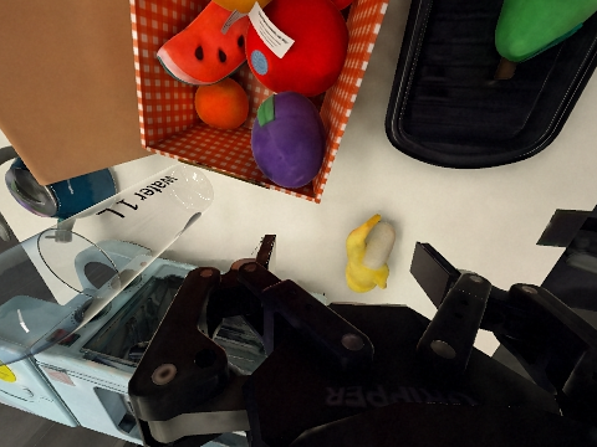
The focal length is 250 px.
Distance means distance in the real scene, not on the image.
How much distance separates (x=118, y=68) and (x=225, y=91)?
0.378ft

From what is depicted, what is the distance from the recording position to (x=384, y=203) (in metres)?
0.332

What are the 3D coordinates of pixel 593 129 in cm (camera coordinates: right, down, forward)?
(28.8, -9.2, 26.0)

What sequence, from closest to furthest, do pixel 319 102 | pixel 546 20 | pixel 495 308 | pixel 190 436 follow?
pixel 190 436 → pixel 495 308 → pixel 546 20 → pixel 319 102

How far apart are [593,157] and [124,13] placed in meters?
0.496

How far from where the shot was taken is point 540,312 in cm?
9.8

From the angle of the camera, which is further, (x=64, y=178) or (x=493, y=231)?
(x=493, y=231)

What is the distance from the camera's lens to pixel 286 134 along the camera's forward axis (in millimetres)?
201

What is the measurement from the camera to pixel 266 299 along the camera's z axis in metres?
0.094

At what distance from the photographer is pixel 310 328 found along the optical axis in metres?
0.077

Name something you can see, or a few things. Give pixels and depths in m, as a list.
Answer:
- purple plush eggplant [285, 152]: 0.204 m
- banana [370, 271]: 0.329 m
- clear water bottle [126, 225]: 0.222 m

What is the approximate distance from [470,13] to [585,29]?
3.37 inches

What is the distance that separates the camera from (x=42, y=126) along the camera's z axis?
0.239 meters

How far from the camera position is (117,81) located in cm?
25.8

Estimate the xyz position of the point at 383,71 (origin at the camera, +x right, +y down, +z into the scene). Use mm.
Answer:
(85, -156, 262)

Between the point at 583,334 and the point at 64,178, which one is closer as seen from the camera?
the point at 583,334

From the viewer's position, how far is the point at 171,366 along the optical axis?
0.065 meters
